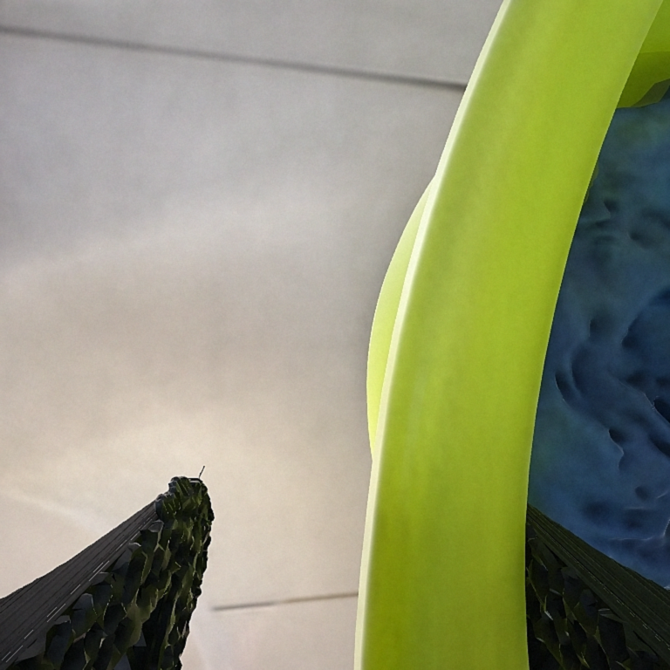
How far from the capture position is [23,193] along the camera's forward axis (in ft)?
0.715

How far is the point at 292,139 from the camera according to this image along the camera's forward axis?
240 mm

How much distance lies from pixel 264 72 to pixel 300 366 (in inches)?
6.27

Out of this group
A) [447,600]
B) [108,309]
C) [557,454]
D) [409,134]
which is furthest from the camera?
[409,134]

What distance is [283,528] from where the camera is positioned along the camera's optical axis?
0.252 metres

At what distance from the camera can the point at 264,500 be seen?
24.9 cm

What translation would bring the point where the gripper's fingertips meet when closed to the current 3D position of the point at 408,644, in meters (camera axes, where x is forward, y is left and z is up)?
(-0.038, -0.010, -0.005)

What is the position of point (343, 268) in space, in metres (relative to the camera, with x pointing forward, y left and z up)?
(0.249, -0.005, 0.038)

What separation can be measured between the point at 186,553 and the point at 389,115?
0.789 ft

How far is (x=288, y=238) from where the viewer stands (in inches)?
9.54

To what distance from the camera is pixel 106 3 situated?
219mm

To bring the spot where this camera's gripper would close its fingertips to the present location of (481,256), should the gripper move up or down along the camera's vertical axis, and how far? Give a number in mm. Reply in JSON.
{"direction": "up", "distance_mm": 46}

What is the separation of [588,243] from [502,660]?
206 mm

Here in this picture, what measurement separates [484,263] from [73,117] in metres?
0.242

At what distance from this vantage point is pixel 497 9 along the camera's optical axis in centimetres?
25.6

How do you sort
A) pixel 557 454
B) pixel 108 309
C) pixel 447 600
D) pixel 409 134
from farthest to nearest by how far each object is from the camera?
pixel 409 134, pixel 108 309, pixel 557 454, pixel 447 600

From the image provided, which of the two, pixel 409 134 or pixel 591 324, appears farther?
pixel 409 134

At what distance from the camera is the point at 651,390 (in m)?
0.203

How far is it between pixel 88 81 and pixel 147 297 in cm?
11.0

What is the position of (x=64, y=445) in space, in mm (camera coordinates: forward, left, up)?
(229, 140, -57)

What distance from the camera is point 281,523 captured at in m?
0.252

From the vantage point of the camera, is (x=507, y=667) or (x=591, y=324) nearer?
(x=507, y=667)

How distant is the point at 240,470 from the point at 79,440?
8.4cm

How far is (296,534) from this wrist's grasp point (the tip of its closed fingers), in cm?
17.8

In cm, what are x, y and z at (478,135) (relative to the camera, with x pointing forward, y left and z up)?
(6.0, -2.0, 2.7)

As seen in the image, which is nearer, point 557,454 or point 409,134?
point 557,454

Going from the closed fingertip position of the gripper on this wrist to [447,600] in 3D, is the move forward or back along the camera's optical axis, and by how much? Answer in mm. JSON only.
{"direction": "back", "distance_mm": 37}
